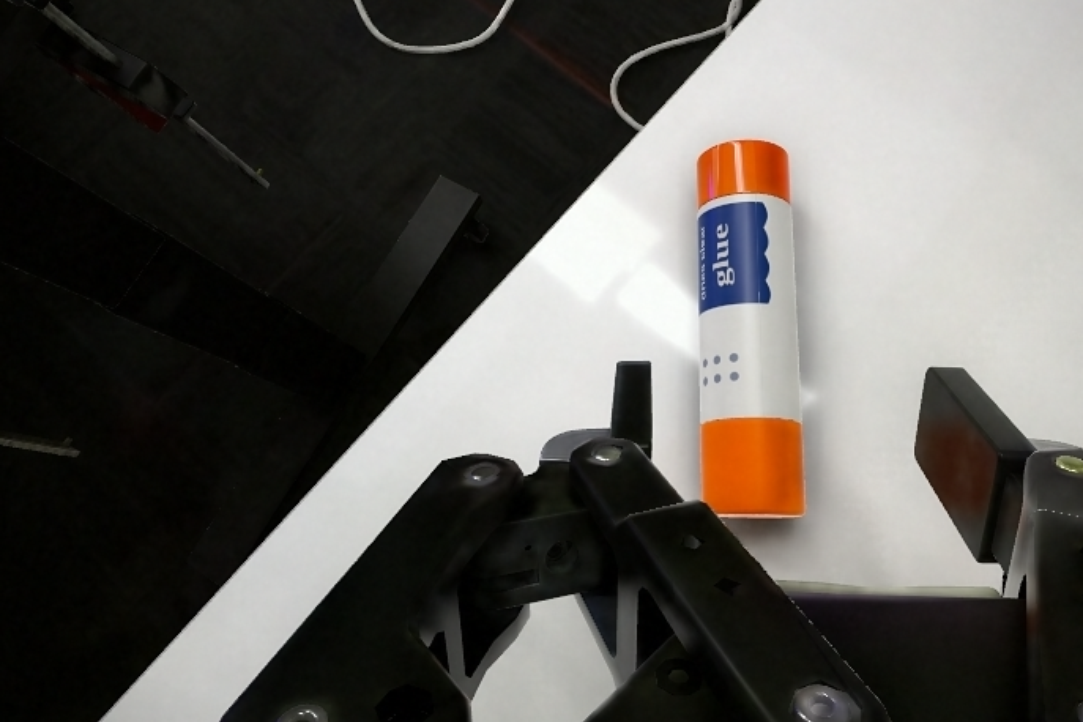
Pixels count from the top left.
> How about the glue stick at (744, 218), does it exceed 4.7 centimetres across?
no
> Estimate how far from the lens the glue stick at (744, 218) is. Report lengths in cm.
21.9
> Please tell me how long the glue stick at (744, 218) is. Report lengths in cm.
7.8
